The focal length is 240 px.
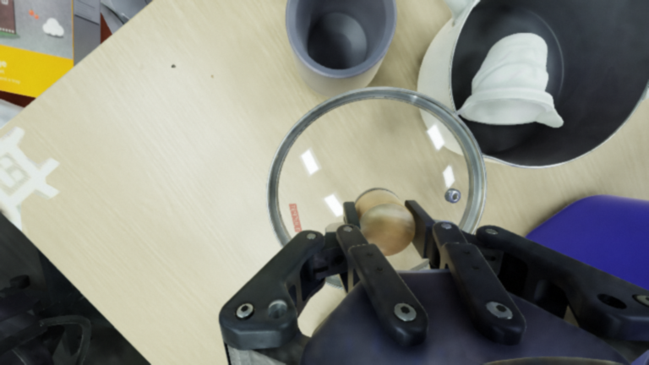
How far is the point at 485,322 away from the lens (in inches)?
2.52

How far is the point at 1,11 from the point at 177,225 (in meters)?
0.46

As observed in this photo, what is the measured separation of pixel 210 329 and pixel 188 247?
12.6 cm

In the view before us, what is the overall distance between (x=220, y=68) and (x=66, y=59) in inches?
13.20

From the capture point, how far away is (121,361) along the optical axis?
127.3 cm

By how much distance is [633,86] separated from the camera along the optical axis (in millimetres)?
204

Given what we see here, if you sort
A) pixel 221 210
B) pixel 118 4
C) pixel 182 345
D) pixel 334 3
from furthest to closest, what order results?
pixel 118 4 > pixel 182 345 > pixel 221 210 > pixel 334 3

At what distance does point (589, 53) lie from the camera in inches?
9.28

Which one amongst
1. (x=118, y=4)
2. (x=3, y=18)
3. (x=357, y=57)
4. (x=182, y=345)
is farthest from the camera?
(x=118, y=4)

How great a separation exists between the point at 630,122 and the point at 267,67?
16.39 inches

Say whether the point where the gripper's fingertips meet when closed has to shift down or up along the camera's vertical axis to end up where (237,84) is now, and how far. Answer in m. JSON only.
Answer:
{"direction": "up", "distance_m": 0.131}

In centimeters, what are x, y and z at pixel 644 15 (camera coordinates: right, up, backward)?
(24.9, 13.0, -19.0)

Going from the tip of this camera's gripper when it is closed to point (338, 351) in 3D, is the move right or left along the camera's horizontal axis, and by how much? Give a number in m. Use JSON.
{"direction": "left", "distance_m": 0.034}

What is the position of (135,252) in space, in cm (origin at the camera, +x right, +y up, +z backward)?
(-24.7, -9.1, -31.8)

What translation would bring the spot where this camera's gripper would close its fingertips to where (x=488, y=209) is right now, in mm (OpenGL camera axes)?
(165, -11, -133)

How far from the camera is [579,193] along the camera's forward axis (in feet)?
0.97

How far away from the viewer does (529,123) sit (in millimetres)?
275

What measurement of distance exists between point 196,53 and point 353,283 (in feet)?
0.95

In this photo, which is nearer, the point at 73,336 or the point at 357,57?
the point at 357,57

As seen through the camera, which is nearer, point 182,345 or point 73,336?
point 182,345

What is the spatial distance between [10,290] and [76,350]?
0.40 metres

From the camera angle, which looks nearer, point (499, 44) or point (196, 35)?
point (499, 44)

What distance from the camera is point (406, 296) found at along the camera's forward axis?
7.2 cm

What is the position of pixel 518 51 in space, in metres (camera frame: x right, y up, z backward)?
(0.174, 0.118, -0.219)

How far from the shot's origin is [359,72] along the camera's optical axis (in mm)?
195

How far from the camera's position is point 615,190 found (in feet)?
0.97

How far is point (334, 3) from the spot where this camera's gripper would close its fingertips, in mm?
201
